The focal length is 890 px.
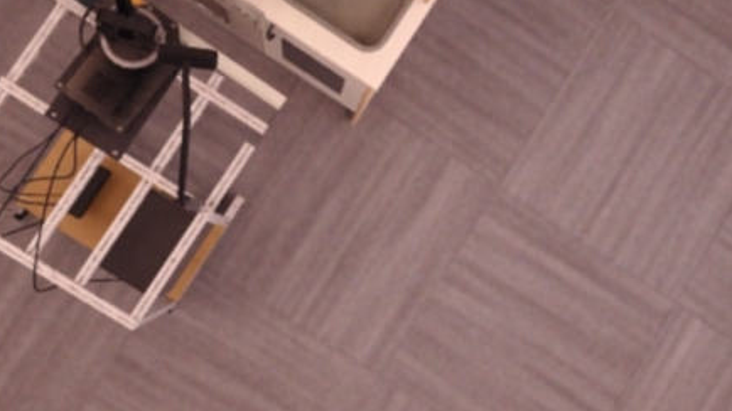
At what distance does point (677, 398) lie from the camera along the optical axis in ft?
8.077

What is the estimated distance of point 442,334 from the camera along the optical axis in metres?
2.417

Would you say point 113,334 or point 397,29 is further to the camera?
point 113,334

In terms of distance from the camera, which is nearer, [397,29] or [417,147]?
[397,29]

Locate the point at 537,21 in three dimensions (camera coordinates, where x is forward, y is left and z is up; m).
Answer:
(2.473, -0.478, 0.516)

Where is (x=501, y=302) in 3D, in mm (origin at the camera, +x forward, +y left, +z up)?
(2433, -374, -267)

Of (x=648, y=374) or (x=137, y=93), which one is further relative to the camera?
(x=648, y=374)

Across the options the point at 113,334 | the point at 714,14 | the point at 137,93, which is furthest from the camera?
the point at 714,14

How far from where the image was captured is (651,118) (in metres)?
2.488

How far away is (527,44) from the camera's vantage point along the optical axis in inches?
97.15

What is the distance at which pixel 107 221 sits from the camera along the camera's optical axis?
89.50 inches

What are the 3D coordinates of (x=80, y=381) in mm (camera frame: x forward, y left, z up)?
(2338, 732, -453)

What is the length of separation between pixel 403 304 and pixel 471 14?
820 mm

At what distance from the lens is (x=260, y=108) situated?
2402 millimetres

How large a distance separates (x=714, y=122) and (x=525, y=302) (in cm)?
75.7

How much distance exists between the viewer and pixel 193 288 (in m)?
2.370

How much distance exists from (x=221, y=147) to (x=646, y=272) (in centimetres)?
122.3

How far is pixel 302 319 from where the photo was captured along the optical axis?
2389mm

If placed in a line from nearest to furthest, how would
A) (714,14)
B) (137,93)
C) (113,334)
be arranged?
(137,93) < (113,334) < (714,14)

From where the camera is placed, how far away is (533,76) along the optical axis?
8.089 feet

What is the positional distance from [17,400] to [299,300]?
74.9 centimetres

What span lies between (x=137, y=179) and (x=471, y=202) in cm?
87.7

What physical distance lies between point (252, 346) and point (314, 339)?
16.4 centimetres
